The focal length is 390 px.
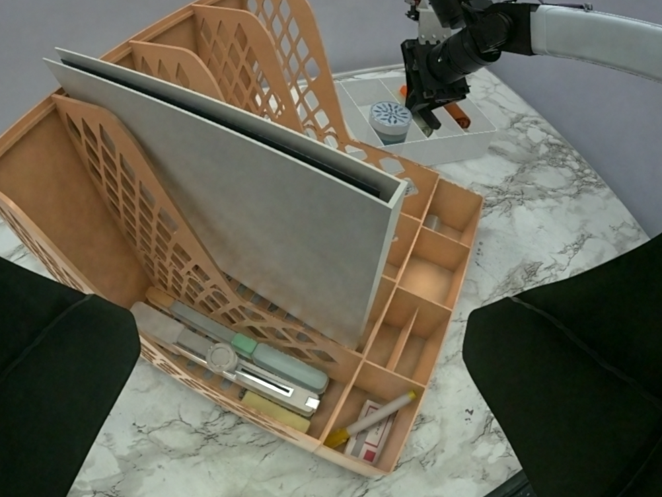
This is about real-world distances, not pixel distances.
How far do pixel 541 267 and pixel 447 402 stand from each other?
0.810ft

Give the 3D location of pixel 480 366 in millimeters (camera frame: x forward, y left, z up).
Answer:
(86, -37, -28)

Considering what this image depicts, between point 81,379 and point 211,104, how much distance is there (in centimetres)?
12.4

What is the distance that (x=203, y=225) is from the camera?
11.76 inches

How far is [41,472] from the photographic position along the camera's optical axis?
44 millimetres

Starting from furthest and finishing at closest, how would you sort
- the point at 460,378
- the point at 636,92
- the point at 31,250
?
the point at 636,92, the point at 460,378, the point at 31,250

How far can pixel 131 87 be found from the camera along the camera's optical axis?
16.9 cm

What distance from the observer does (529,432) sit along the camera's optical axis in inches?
2.49

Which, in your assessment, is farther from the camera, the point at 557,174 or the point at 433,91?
the point at 557,174

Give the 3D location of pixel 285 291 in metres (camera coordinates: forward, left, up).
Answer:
(0.333, 0.039, -0.038)

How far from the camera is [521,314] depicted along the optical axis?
7.1 centimetres

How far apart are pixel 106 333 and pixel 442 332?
31.7cm

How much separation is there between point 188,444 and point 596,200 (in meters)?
0.735

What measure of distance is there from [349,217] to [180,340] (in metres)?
0.284

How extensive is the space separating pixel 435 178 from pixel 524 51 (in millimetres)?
183

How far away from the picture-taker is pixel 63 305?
0.202 ft

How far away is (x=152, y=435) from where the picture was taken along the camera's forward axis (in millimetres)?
335

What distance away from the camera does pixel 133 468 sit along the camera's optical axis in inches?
12.28

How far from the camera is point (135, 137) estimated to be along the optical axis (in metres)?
0.208

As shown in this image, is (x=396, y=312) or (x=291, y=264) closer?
(x=291, y=264)

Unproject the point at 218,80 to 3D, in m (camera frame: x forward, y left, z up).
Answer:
(0.350, 0.111, 0.170)

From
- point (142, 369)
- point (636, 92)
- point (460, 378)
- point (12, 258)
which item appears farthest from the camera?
point (636, 92)
